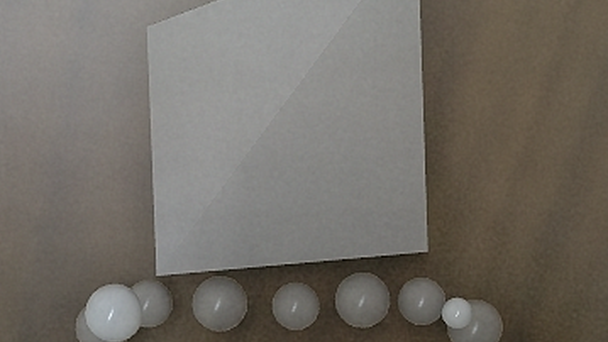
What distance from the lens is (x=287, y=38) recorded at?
118 millimetres

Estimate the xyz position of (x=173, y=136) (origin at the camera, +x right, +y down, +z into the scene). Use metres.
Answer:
(-0.013, -0.004, 0.119)

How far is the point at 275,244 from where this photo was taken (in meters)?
0.119

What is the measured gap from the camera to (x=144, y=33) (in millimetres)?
120

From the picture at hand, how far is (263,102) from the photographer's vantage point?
11.8 cm

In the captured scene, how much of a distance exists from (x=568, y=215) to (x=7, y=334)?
0.061 metres

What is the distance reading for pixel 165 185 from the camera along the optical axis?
119mm

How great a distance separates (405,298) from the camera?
121 mm

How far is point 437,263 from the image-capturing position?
0.409 ft

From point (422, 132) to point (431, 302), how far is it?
1.7cm

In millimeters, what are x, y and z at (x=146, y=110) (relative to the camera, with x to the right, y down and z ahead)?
(-16, -6, 121)

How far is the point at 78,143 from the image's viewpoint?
12.2cm

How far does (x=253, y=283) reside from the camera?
0.410 ft

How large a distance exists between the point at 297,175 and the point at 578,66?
3.1cm

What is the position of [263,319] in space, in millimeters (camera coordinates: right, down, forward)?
(-4, 16, 126)

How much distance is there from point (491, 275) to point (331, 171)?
0.021 meters

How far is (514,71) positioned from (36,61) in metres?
0.049
